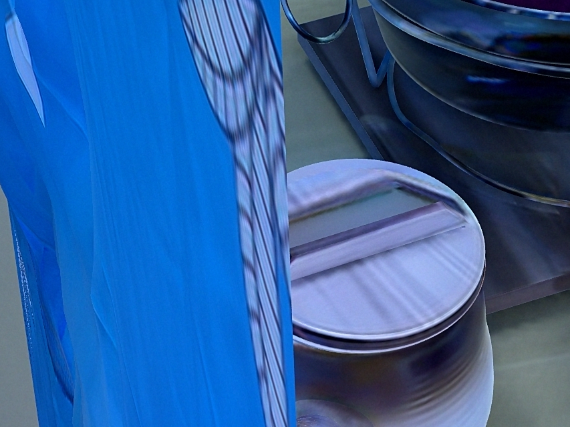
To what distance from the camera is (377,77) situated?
114.6cm

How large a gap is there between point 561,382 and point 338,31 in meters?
0.181

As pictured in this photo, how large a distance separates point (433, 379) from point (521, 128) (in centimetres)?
17.0

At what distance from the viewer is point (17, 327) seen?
2.106 m

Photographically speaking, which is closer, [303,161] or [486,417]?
[486,417]

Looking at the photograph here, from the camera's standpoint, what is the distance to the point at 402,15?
1.044 m

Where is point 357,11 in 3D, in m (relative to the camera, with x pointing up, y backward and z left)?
(0.096, -1.137, -0.035)

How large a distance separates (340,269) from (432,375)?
5.5cm

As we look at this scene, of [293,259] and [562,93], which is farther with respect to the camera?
[562,93]

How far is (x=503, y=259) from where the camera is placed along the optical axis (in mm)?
1060

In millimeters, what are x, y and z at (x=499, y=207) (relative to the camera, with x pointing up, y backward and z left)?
(3, -1085, -98)

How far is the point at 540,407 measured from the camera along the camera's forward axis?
1.026 meters

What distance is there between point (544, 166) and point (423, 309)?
213 millimetres

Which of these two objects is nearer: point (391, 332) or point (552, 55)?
point (391, 332)

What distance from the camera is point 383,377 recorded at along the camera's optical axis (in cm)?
92.1

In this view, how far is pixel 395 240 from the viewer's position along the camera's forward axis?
0.930 meters

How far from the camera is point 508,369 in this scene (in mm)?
1043
